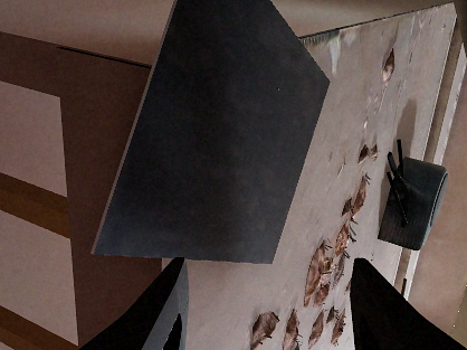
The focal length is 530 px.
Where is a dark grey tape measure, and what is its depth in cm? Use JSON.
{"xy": [410, 225], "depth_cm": 47.3}
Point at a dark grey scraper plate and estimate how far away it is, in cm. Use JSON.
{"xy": [206, 82], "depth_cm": 15.8}
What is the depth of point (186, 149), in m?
0.158
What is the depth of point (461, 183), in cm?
68.6
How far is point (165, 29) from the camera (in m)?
0.135
